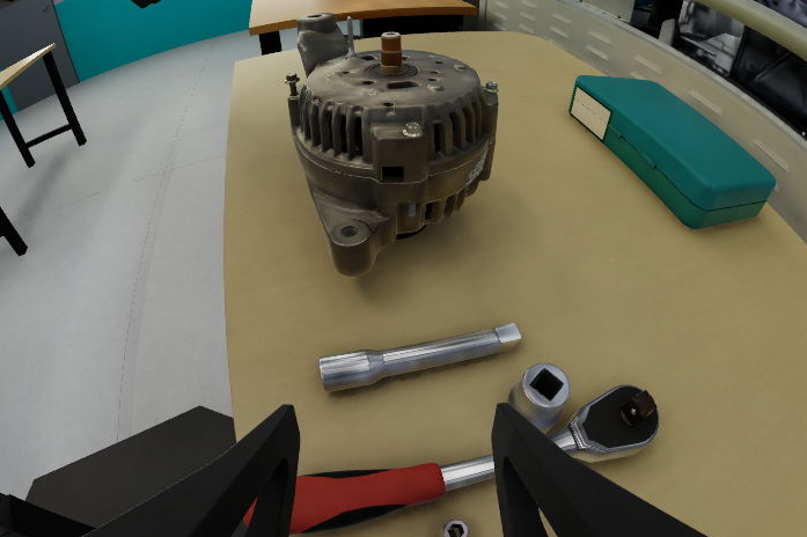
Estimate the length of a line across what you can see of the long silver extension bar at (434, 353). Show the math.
True size ≈ 12.2 cm
Edges: (321, 374), (520, 338)
Apparent size = √((520 − 321)² + (374 − 338)²) = 202 px
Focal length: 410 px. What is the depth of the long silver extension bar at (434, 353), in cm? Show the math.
Depth = focal length × true size ÷ apparent size = 410 × 12.2 ÷ 202 = 24.8 cm
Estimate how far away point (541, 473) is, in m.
0.07
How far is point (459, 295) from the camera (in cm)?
28.5
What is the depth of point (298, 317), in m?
0.28
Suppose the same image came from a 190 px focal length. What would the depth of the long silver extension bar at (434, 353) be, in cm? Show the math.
Depth = focal length × true size ÷ apparent size = 190 × 12.2 ÷ 202 = 11.5 cm
